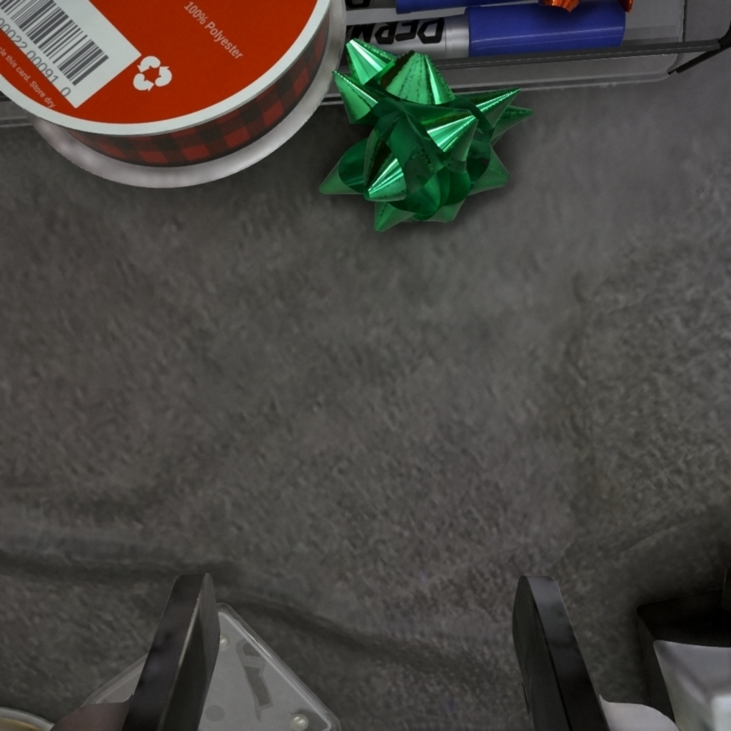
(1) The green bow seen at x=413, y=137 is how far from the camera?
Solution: Approximately 8.1 inches.
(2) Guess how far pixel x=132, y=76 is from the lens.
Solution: Approximately 6.1 inches.
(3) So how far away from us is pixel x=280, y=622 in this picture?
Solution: Approximately 10.5 inches.
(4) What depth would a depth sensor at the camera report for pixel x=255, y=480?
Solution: Approximately 9.9 inches.
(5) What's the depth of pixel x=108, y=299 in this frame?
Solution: Approximately 9.3 inches.
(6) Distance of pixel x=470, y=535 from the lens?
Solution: Approximately 10.1 inches.
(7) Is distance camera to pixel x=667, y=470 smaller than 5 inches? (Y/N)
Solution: N.
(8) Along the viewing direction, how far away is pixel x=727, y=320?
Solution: Approximately 9.3 inches.
